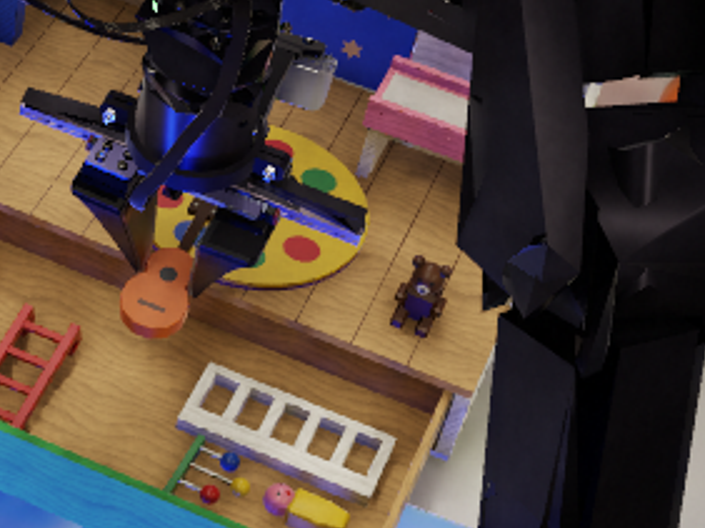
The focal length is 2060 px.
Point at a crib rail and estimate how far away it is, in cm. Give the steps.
Position in the image: (323, 471)
Endpoints: (192, 392), (382, 470)
Apparent size = sqrt((382 - 192)**2 + (470 - 392)**2) = 205 px
Actual size ~ 10.3 cm
Distance from the camera = focal length * actual size / apparent size = 2060 * 10.3 / 205 = 103.5 cm
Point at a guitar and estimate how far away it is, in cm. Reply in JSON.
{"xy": [168, 274], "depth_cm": 101.5}
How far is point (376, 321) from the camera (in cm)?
105.1
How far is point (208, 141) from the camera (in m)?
0.906
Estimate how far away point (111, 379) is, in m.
1.062
